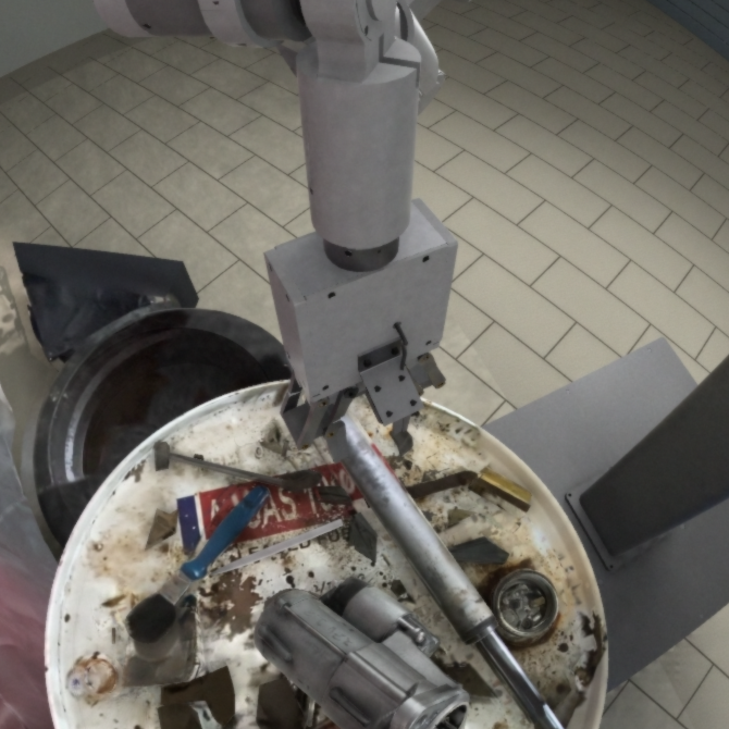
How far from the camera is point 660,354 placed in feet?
3.906

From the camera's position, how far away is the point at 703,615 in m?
0.911

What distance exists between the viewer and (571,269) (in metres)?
1.827

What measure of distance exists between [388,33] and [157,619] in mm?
539

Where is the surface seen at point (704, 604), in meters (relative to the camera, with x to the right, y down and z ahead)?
(0.663, 0.452, 0.920)

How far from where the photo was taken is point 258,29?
0.174 metres

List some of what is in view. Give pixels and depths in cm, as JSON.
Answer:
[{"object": "silver starter motor", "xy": [363, 637], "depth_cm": 44.9}, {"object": "flat gray scrap", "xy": [174, 664], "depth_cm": 49.5}, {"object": "silver shock absorber", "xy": [449, 583], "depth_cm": 51.2}]

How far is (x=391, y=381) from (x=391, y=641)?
247 mm

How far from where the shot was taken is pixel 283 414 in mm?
401

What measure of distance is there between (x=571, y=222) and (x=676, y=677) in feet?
4.939

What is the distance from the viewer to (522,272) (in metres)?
1.818

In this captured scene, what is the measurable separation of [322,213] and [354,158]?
1.50 inches

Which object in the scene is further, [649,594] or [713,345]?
[713,345]

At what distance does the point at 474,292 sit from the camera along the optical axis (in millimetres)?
1780

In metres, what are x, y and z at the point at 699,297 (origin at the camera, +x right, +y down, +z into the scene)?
(1.157, -0.256, 1.779)

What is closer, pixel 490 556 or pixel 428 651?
pixel 428 651

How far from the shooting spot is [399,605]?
0.491m

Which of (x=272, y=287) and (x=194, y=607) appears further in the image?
(x=194, y=607)
